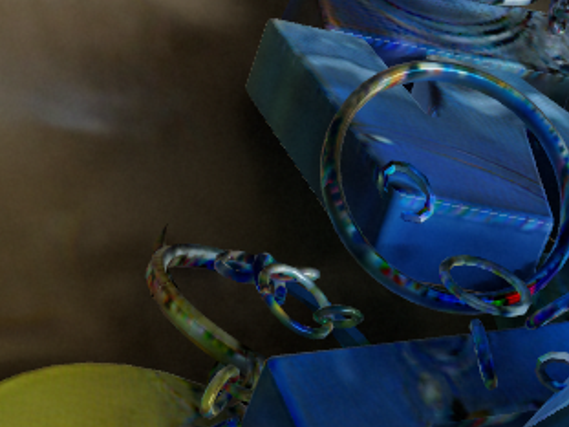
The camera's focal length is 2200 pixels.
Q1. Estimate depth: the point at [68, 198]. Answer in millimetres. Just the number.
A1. 209

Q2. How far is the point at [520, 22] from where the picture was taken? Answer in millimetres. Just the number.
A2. 241

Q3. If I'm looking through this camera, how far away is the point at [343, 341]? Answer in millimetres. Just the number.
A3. 209

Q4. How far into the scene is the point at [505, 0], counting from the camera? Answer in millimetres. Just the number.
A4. 237

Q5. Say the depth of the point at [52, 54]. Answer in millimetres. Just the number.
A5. 222

